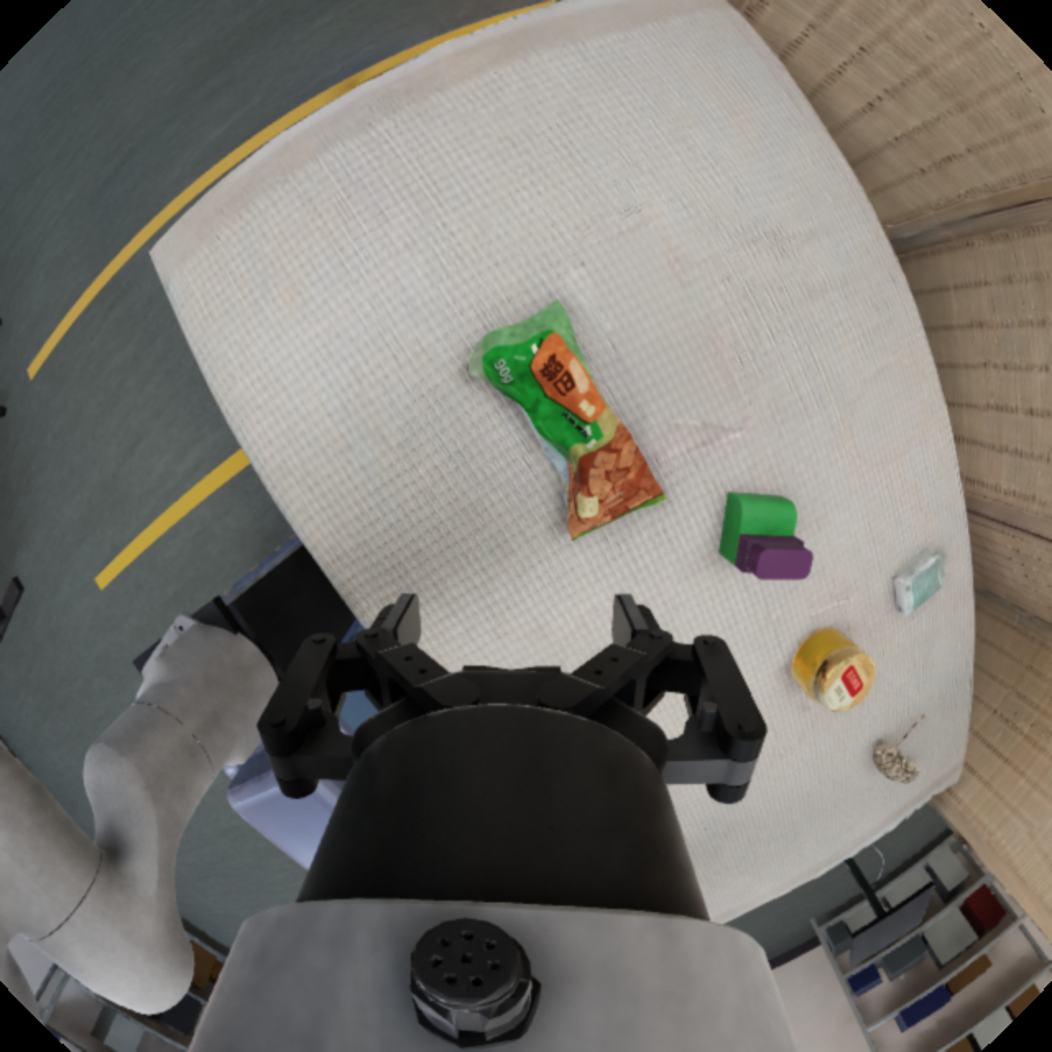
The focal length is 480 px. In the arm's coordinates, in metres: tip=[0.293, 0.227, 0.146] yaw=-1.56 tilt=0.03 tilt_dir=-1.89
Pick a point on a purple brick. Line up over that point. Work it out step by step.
Purple brick: pixel (781, 554)
Where the gripper would land: (513, 499)
Gap right in the image ≈ 0.229 m
Gap up in the image ≈ -0.031 m
Image right, in the arm's axes = (cos(yaw), sin(yaw)) = (cos(-1.56), sin(-1.56)) = (0.011, -1.000)
Image up, in the arm's axes = (-sin(yaw), cos(yaw)) = (1.000, 0.011)
Move = gap right × image right + gap up × image up = 0.229 × (0.011, -1.000) + (-0.031) × (1.000, 0.011) = (-0.028, -0.229) m
New position = tip + move = (0.293, 0.227) + (-0.028, -0.229) = (0.265, -0.002) m
Length of the move = √((-0.028)² + (-0.229)²) = 0.231 m
Already lined up (within 0.02 m)? 0.231 ≥ 0.02, so no
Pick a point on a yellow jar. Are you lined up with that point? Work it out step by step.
Yellow jar: pixel (802, 661)
Where the gripper would land: (513, 499)
Gap right in the image ≈ 0.324 m
Gap up in the image ≈ -0.182 m
Image right, in the arm's axes = (cos(yaw), sin(yaw)) = (cos(-1.56), sin(-1.56)) = (0.011, -1.000)
Image up, in the arm's axes = (-sin(yaw), cos(yaw)) = (1.000, 0.011)
Move = gap right × image right + gap up × image up = 0.324 × (0.011, -1.000) + (-0.182) × (1.000, 0.011) = (-0.178, -0.326) m
New position = tip + move = (0.293, 0.227) + (-0.178, -0.326) = (0.115, -0.099) m
Length of the move = √((-0.178)² + (-0.326)²) = 0.371 m
Lined up (within 0.02 m)? 0.371 ≥ 0.02, so no
